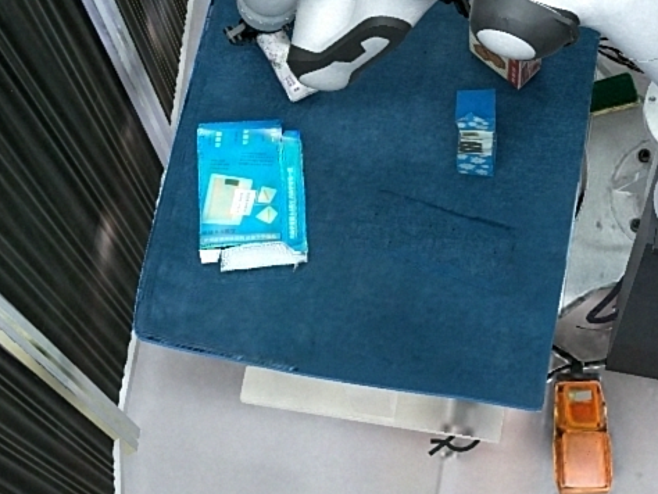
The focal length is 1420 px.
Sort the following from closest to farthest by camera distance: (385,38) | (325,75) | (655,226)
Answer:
(385,38), (325,75), (655,226)

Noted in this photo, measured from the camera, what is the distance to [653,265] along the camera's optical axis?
2.096 meters

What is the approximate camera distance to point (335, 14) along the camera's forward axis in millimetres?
1839

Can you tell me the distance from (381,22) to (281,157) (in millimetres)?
454

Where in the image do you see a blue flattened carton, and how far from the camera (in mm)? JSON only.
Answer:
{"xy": [260, 178], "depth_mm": 2098}

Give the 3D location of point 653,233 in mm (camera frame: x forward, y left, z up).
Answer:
(2019, -460, 19)

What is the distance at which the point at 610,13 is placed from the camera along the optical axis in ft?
4.953

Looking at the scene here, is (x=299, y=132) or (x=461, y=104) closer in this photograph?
(x=461, y=104)

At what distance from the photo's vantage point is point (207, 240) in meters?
2.076

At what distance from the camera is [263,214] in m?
2.080

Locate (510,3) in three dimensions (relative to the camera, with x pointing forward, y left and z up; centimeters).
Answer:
(150.5, -19.1, 25.7)

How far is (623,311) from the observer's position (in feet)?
7.641

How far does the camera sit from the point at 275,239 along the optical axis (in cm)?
206.5

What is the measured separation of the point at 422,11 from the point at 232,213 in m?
0.522

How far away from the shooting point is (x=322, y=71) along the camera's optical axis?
1.835m

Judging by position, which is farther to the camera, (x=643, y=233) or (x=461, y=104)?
(x=643, y=233)

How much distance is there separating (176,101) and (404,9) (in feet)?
3.980

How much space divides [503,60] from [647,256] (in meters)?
0.354
